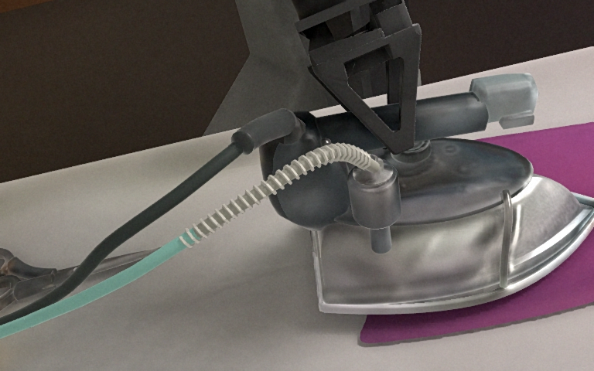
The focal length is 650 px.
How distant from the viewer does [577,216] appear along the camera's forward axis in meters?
0.481

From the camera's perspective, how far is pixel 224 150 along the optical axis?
1.091ft

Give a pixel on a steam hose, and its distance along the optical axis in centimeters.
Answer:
(151, 260), 33.6 centimeters

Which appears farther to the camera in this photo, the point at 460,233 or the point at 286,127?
the point at 460,233

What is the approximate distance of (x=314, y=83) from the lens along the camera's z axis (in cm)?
123.1

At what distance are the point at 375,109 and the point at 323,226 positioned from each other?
0.300 feet

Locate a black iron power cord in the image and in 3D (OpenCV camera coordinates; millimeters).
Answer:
[246,138], at (-26, -24, 332)

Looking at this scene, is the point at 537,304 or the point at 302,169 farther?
the point at 537,304

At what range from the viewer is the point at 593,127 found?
572 mm

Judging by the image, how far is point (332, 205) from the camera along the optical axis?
436 millimetres

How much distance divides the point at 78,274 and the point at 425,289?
0.233 metres

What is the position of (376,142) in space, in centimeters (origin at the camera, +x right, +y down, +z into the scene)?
(5.1, -2.8, 41.9)

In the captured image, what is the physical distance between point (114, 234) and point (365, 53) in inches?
7.10

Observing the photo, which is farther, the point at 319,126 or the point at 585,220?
the point at 585,220

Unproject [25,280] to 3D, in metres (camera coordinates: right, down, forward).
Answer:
(-0.236, 0.083, 0.564)

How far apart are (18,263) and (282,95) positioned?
0.724m

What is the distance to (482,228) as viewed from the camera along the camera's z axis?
44.1cm

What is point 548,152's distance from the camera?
56.0cm

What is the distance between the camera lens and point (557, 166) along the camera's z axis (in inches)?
21.47
